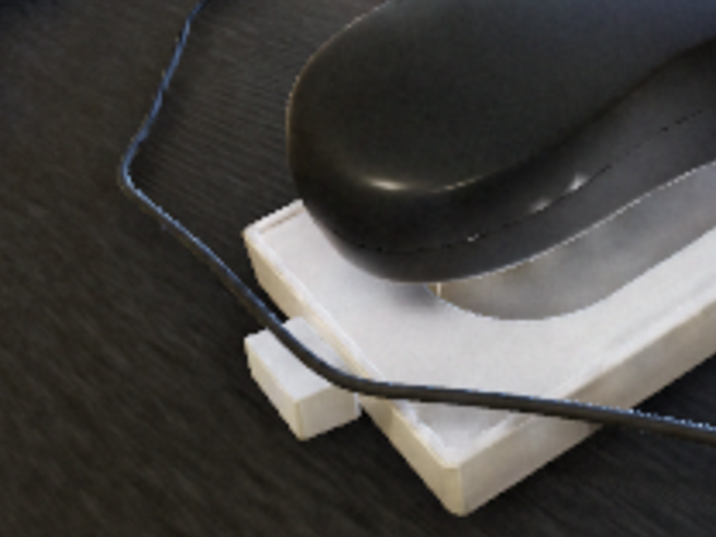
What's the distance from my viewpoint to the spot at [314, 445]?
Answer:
21.5 centimeters
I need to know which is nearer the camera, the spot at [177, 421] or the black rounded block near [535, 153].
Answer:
the black rounded block near [535, 153]
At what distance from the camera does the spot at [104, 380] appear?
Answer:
24.0 centimeters
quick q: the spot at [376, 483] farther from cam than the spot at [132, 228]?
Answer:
no
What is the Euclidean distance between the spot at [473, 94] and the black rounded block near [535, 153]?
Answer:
1.9 centimeters
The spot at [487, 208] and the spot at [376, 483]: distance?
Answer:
6.2 centimeters
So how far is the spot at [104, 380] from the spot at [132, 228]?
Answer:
6.1 centimeters
